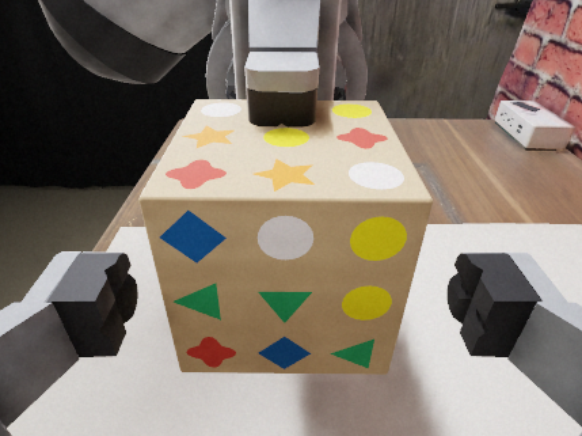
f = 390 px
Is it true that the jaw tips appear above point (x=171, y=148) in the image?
No.
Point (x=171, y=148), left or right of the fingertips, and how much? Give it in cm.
In the left-right direction, point (x=171, y=148) is displaced from the claw by 2.7 centimeters to the left.
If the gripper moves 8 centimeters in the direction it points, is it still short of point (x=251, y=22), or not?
No
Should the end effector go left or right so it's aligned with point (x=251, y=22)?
To grasp point (x=251, y=22), the jaws have to slide left.
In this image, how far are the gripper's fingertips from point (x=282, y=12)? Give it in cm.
Point (x=282, y=12) sits 7.1 centimeters from the gripper's fingertips.
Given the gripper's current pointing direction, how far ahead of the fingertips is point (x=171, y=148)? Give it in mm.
Point (x=171, y=148) lies ahead of the gripper tips, along the gripper axis, by 8 millimeters.
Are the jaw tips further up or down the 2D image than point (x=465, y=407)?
The jaw tips are further up in the 2D image.
